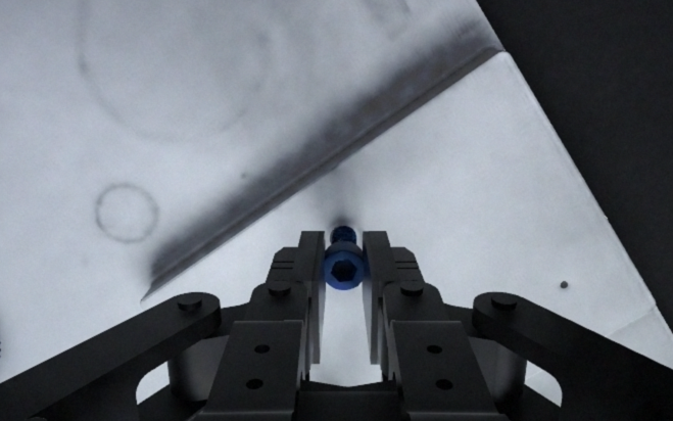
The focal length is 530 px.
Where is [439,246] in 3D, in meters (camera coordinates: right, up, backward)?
(0.035, -0.012, -0.180)

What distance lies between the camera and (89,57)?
0.577ft

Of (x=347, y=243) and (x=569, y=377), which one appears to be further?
(x=347, y=243)

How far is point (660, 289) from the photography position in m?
0.206

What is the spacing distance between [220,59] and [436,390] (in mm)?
137

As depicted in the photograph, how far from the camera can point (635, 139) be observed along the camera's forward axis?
18.8 centimetres

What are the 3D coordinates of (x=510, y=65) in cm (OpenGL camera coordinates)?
(5.3, 4.4, -16.2)

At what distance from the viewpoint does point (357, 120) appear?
18.1 cm

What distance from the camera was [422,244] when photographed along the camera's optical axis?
180mm

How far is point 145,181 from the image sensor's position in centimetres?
18.9

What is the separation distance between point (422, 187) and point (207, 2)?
0.091 metres

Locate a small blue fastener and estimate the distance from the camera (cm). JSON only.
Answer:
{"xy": [346, 273], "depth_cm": 15.8}

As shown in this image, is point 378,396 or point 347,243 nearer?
point 378,396

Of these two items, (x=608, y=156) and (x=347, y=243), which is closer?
(x=347, y=243)

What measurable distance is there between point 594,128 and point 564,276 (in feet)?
0.174

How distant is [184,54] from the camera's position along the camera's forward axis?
17.5 centimetres

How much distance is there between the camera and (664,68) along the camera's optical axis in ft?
0.593

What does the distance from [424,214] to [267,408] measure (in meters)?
0.116
